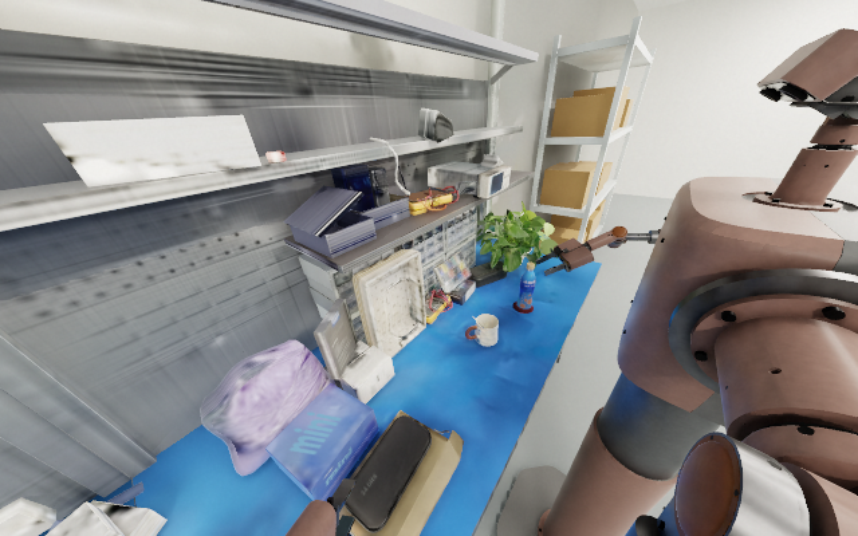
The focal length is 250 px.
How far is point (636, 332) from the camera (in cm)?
40.5
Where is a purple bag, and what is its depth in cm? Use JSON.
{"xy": [262, 408], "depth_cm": 58.9}
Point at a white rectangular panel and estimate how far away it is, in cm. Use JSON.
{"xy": [128, 162], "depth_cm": 39.7}
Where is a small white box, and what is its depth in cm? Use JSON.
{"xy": [376, 362], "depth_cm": 80.1}
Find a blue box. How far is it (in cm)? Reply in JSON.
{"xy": [319, 450], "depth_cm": 58.2}
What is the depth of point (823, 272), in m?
0.220
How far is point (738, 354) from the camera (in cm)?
23.0
